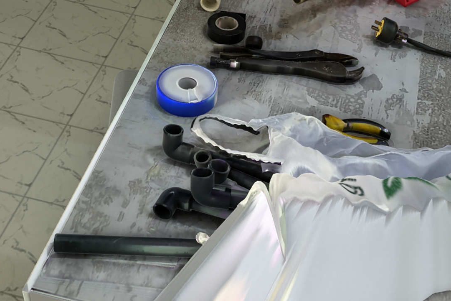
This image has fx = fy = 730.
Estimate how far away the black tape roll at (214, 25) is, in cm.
115.3
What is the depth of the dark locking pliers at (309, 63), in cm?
110.0
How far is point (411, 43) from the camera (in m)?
1.162
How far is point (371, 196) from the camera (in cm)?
78.1
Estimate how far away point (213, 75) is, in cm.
103.8
